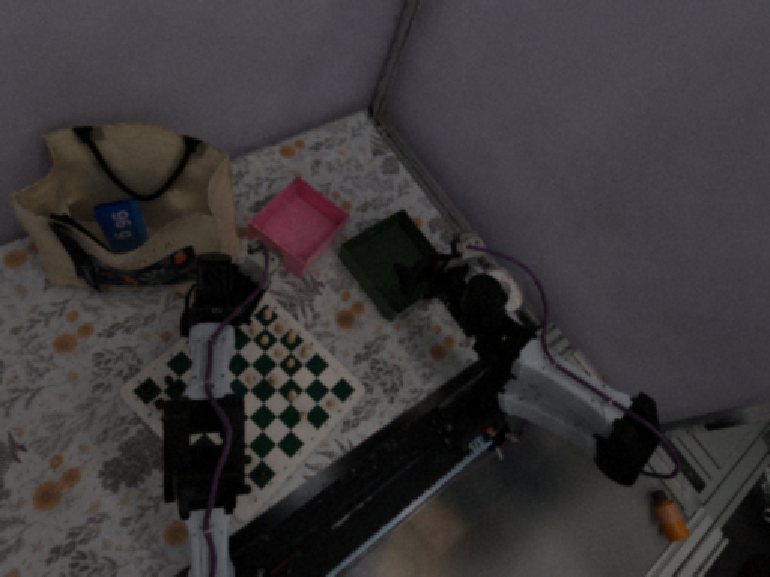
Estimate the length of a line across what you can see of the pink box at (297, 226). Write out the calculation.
True size ≈ 16.1 cm
Opposite edges: (268, 204), (327, 249)
Apparent size = sqrt((327 - 268)^2 + (249 - 204)^2) = 74 px
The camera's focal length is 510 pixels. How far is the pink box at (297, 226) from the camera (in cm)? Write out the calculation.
Distance from the camera = focal length * true size / apparent size = 510 * 16.1 / 74 = 111.0 cm
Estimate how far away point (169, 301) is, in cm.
104.2
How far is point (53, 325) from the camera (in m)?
0.97
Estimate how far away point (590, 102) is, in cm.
94.5
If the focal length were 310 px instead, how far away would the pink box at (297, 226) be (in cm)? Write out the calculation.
Distance from the camera = focal length * true size / apparent size = 310 * 16.1 / 74 = 67.4 cm
